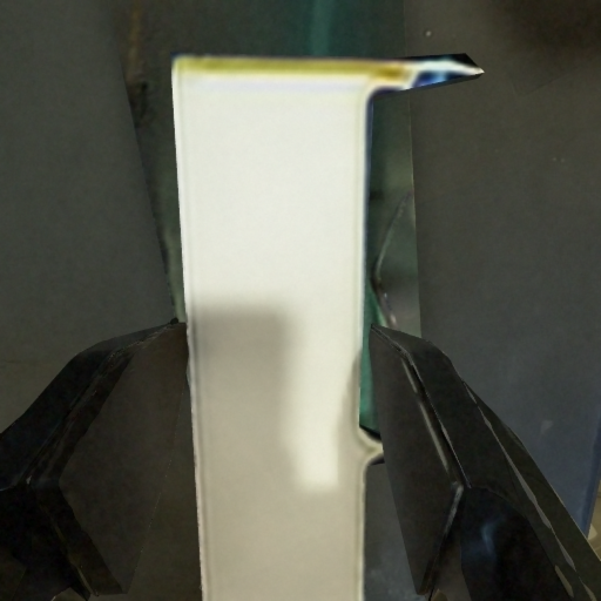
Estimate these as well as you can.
Distance to the spot at 404,203 exceeds distance to the white strip at 270,288 by how much? Spell it out.
fifty-one millimetres
which is nearer, the spot at 148,133 or the spot at 311,366
the spot at 311,366
What's the distance to the spot at 283,522 from the camera position? Spell it out.
ninety-seven millimetres
Need the farther of the spot at 197,379 and the spot at 146,174 from the camera.
the spot at 146,174
What's the length of the vector from the white strip at 270,288 to the spot at 283,522? Spell it out.
sixty-five millimetres
The spot at 269,4 closer than 200 millimetres to the lens? True or false?
true
